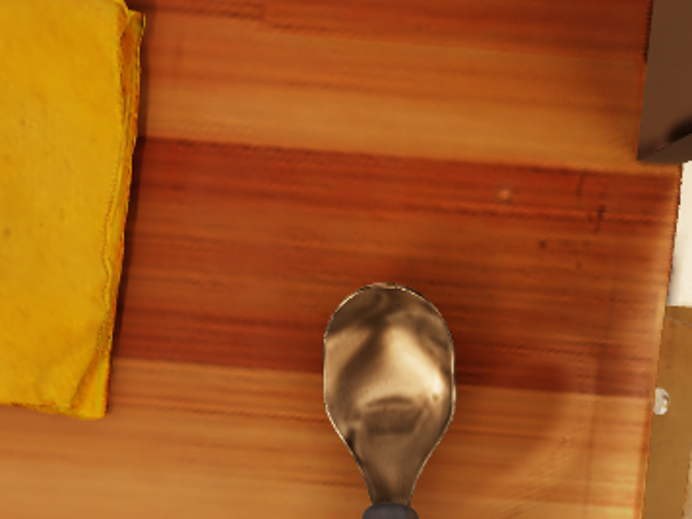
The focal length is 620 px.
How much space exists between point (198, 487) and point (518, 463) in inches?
3.43

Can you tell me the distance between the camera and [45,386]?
16.9cm

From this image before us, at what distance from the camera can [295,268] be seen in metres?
0.166

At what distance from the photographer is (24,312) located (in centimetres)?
16.9

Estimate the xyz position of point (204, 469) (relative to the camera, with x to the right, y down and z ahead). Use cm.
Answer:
(-3.7, 5.7, 17.0)

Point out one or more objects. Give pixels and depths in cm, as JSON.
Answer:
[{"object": "spoon", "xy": [406, 366], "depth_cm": 14.1}]

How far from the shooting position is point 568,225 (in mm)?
157

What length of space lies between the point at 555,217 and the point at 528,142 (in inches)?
0.83

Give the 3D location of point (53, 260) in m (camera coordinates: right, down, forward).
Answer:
(-0.074, 0.001, 0.168)

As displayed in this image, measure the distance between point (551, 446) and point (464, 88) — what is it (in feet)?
0.322

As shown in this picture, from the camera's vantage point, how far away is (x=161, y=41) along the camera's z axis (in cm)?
16.9

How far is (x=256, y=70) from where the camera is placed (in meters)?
0.166

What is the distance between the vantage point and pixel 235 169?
16.7 cm

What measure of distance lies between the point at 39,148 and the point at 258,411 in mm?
87

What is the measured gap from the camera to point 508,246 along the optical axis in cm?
15.9
